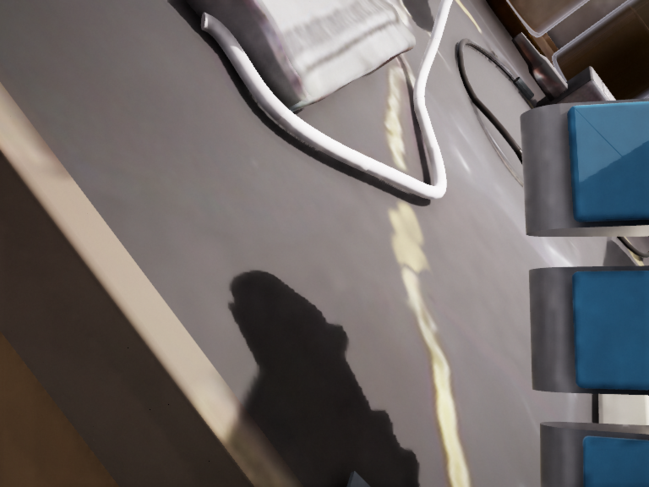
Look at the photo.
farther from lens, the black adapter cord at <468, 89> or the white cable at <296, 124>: the black adapter cord
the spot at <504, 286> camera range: 26 cm
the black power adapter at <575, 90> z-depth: 44 cm
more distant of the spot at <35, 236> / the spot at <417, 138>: the spot at <417, 138>
